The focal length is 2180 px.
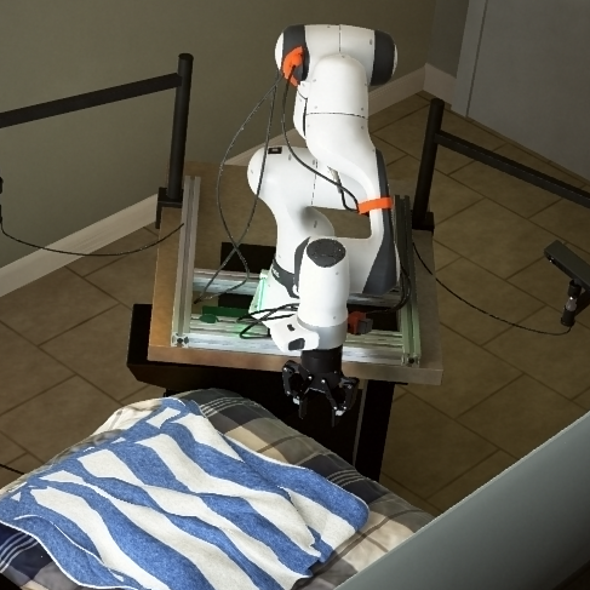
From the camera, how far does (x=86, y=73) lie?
555.9cm

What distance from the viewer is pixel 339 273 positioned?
3717 millimetres

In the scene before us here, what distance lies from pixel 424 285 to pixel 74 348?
1270mm

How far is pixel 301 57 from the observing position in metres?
3.87

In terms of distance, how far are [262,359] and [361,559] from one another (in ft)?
1.83

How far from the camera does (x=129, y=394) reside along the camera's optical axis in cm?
542.0

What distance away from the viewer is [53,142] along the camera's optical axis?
5588 mm

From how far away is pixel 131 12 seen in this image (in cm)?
558.3

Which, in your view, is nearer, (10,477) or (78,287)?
(10,477)

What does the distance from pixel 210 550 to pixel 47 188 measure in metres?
1.98

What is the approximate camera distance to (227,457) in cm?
412.6

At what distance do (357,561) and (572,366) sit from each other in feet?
6.18

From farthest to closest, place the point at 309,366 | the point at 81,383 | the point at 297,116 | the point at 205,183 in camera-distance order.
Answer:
the point at 81,383 → the point at 205,183 → the point at 297,116 → the point at 309,366

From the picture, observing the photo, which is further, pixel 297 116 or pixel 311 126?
pixel 297 116

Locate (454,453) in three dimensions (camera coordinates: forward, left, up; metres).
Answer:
(5.364, -0.394, -0.391)

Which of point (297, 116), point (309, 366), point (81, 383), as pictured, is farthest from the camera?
point (81, 383)

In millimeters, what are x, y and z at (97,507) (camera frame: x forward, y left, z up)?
(3965, 359, -386)

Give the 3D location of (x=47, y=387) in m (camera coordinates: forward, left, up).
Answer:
(5.410, 0.614, -0.229)

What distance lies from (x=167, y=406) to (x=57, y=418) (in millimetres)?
1093

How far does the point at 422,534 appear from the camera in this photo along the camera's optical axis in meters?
1.95

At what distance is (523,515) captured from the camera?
6.509 ft

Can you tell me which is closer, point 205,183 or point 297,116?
point 297,116

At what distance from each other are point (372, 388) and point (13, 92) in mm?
1261
